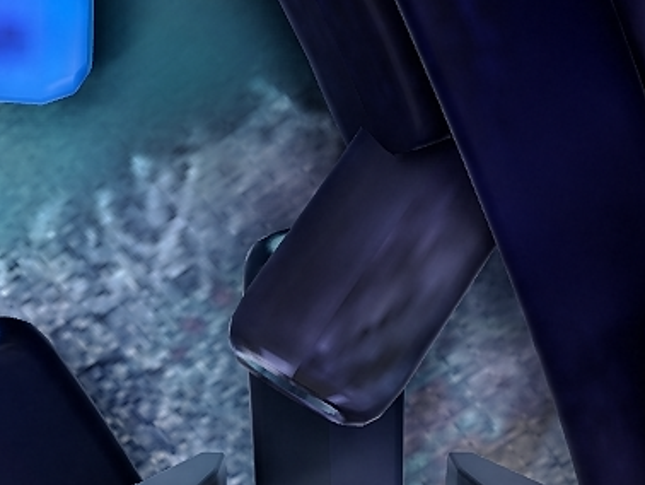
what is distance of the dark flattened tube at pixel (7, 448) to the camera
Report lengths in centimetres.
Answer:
18.8 centimetres
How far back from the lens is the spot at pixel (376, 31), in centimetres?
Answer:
15.9 centimetres
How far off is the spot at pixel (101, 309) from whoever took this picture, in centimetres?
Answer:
20.0 centimetres
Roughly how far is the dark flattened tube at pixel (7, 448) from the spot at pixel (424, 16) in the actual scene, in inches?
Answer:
3.7 inches
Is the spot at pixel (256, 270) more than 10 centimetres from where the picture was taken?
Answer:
yes
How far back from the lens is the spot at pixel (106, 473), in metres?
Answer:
0.195 metres
